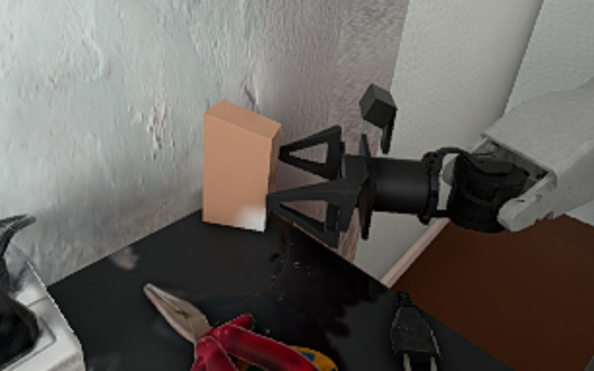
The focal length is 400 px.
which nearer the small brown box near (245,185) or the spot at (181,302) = the spot at (181,302)
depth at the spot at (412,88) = 901 mm
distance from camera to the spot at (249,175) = 388 mm
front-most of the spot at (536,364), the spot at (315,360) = the spot at (315,360)
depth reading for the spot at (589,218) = 1857 mm
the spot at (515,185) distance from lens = 385 mm
